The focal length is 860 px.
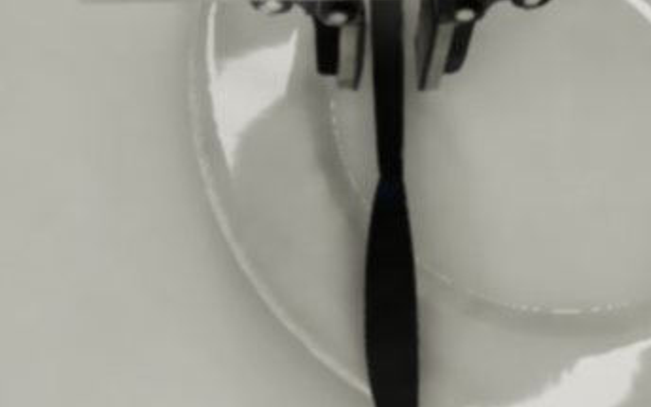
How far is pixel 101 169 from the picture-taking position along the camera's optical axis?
315 millimetres

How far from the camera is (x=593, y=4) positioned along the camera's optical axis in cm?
31.6

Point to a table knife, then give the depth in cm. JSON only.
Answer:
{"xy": [383, 347], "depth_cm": 27.0}

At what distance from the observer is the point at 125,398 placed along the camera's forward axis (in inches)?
11.70

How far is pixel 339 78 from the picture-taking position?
280mm

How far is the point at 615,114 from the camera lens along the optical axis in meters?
0.308

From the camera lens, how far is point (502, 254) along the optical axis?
0.298 metres

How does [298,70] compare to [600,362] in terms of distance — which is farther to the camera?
[298,70]

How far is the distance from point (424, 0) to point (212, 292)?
123 millimetres

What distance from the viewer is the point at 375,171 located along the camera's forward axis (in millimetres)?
305

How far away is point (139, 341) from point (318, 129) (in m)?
0.099

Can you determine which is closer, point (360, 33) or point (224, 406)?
point (360, 33)

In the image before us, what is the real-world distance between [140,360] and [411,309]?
0.327ft

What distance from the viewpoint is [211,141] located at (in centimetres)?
28.6

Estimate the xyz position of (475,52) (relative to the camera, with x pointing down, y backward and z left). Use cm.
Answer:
(-5.4, -31.2, -5.3)

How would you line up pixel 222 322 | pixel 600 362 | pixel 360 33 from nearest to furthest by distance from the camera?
1. pixel 360 33
2. pixel 600 362
3. pixel 222 322

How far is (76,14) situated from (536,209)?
0.186 m

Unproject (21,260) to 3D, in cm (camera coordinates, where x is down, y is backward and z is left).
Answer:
(2.1, -30.8, 11.1)
